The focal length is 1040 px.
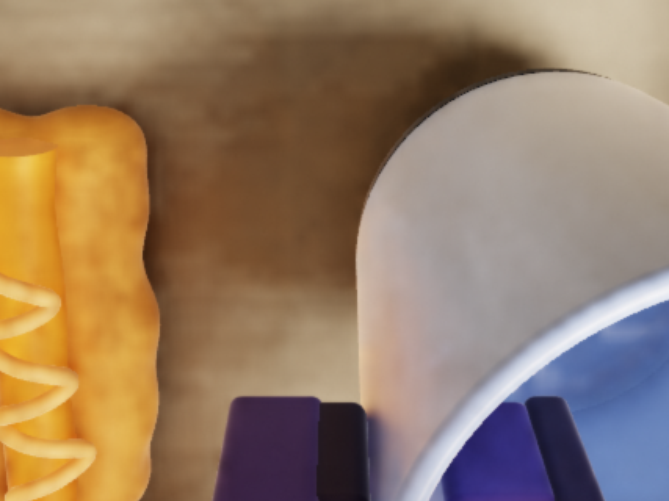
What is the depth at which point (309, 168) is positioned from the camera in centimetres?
23.1

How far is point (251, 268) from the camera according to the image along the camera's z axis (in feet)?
0.787

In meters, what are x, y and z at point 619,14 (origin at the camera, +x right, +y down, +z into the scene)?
(0.062, -0.051, 0.223)

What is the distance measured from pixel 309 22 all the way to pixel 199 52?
0.079 ft

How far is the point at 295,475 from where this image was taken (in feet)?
0.376

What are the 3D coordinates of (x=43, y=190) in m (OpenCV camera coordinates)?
(-0.057, -0.012, 0.204)

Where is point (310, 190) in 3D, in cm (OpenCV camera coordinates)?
(-0.5, -1.4, 23.4)

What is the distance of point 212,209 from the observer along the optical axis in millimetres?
233

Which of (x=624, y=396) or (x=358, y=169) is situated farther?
(x=358, y=169)

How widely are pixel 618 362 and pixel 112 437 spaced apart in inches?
4.35

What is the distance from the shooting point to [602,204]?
0.368 feet

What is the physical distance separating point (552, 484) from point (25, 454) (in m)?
0.143

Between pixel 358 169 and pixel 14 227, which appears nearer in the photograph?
pixel 14 227

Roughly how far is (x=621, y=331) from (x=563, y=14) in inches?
2.76

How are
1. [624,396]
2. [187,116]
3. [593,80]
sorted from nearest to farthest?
[593,80] → [624,396] → [187,116]

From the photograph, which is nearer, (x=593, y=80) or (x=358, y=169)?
(x=593, y=80)

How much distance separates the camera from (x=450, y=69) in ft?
0.739

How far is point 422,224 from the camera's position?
14.3 centimetres

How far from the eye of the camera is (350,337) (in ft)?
0.816

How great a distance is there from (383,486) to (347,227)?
13.3 cm

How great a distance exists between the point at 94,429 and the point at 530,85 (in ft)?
0.404

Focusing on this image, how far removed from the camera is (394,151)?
0.620 feet

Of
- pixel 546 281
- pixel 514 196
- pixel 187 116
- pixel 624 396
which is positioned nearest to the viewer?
pixel 546 281
